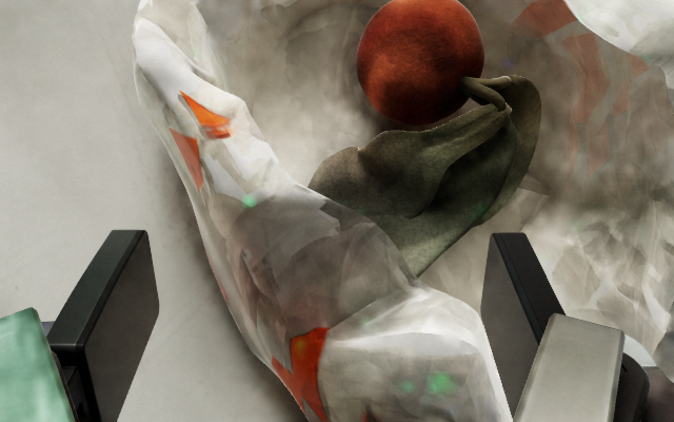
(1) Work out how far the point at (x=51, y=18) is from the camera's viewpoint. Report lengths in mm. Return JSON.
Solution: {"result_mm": 353}
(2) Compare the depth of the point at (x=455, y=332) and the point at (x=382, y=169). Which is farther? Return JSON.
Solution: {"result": "point at (x=382, y=169)"}
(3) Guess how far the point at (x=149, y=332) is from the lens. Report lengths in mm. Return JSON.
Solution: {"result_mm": 134}
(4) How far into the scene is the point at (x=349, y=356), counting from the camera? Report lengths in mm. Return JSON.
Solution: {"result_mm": 331}
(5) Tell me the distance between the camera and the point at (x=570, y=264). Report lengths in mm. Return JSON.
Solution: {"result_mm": 393}
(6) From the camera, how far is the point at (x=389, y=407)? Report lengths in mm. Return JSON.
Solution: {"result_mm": 332}
